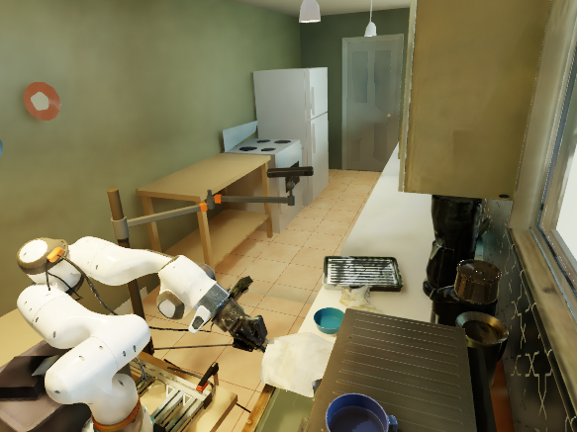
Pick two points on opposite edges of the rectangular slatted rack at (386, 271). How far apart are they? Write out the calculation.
Real size ~ 28.6 cm
Edges: (327, 271), (394, 273)
Size in the image = sqrt((394 - 327)**2 + (273 - 271)**2) = 67 px
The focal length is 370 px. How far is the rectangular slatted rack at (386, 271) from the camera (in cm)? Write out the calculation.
Depth = focal length * real size / size in the image = 370 * 28.6 / 67 = 157.9 cm
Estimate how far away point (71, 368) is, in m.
0.82
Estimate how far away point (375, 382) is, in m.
0.77
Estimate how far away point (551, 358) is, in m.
0.71
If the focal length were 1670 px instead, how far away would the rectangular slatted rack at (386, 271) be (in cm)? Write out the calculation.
Depth = focal length * real size / size in the image = 1670 * 28.6 / 67 = 712.9 cm
